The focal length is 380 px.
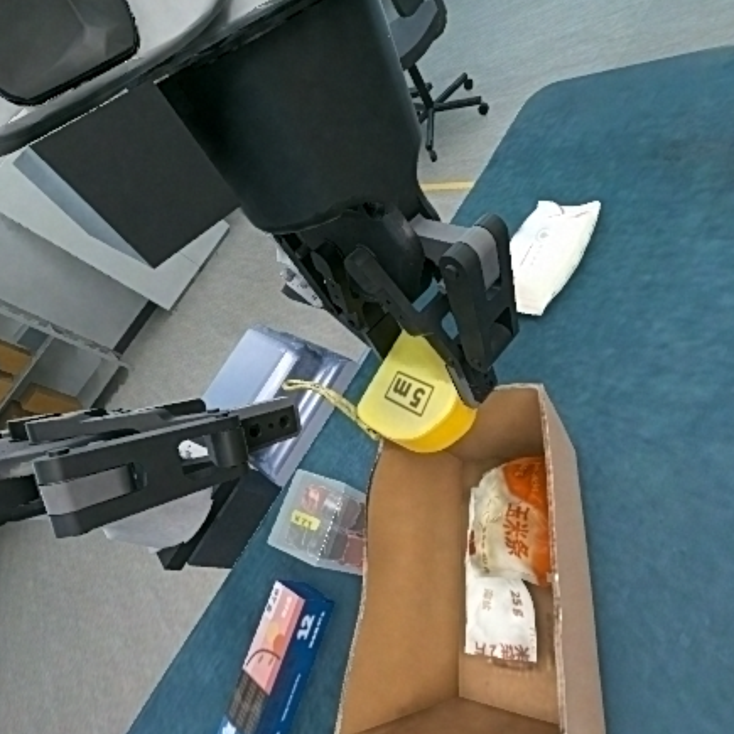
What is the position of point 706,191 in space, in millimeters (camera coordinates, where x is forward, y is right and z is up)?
(386, 403, 197)

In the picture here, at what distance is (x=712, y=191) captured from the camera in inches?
15.00

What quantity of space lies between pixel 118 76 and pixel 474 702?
0.427 metres

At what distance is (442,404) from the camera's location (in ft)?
0.660

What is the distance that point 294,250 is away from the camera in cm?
22.1

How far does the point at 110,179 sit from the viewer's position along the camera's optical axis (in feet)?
0.292

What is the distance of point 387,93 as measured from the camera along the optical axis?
4.91 inches

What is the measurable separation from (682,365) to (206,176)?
41.4 centimetres

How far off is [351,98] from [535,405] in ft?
0.749

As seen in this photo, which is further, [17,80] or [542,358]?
[542,358]

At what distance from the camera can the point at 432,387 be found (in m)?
0.211

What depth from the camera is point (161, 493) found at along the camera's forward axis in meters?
0.142

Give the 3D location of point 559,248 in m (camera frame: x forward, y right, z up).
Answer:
(0.446, 0.255, 0.140)

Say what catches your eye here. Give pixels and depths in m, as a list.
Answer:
- white wet wipes pack (539, 257): 0.461 m
- yellow tape measure (399, 407): 0.220 m
- biscuit box (280, 663): 0.391 m

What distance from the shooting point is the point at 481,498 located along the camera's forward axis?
0.327 m

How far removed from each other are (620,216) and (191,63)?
507 mm
